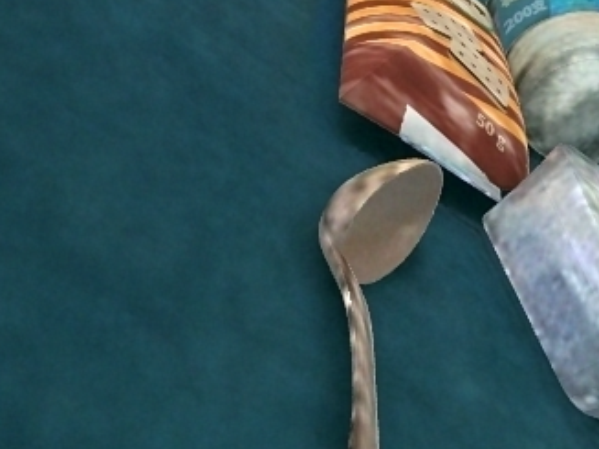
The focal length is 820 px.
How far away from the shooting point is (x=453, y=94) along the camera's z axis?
296 millimetres

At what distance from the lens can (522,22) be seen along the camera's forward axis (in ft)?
1.26

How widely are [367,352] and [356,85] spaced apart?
0.10 meters

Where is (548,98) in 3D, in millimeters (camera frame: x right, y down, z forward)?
(116, -59, 372)

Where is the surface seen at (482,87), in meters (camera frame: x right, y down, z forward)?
(0.071, -0.053, 0.312)

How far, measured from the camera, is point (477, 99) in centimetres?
30.5

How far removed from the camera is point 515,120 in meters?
0.32

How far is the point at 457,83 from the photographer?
0.986ft

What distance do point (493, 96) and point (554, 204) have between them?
5.0cm

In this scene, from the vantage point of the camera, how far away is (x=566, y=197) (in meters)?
0.29

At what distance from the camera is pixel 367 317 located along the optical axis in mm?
211

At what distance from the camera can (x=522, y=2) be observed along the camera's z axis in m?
0.39
